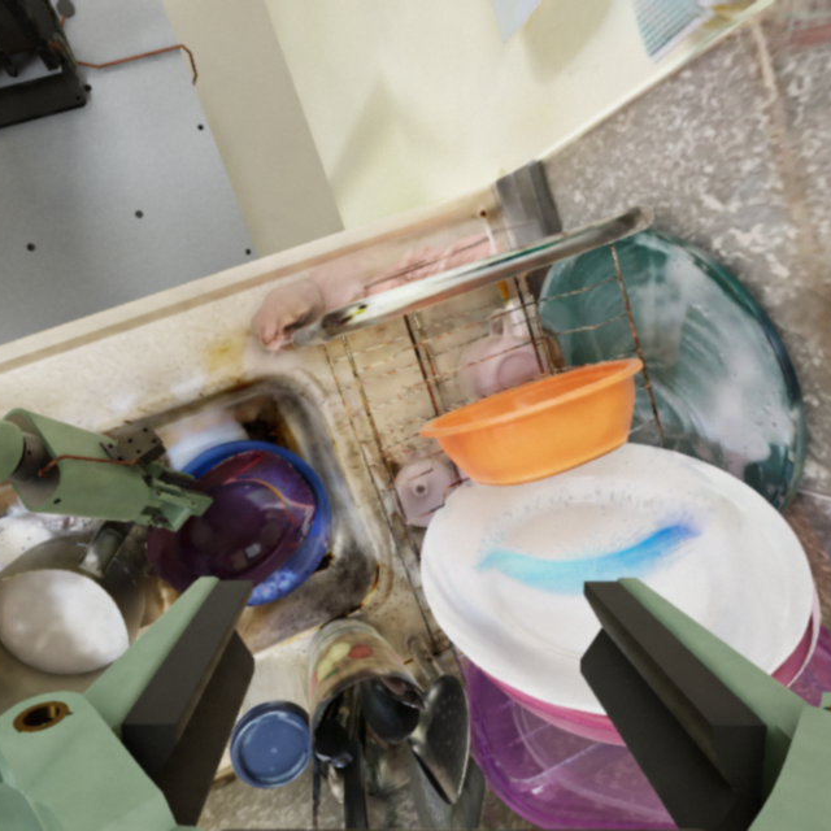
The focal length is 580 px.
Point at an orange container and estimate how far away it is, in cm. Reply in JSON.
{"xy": [509, 434], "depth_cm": 36.3}
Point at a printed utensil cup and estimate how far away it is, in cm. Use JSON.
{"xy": [359, 643], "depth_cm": 58.5}
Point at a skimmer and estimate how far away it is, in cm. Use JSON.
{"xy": [444, 717], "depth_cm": 48.3}
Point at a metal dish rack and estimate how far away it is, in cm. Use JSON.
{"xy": [326, 326], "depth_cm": 38.4}
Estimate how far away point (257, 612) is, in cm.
73.7
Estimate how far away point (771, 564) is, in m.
0.37
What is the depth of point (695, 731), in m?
0.09
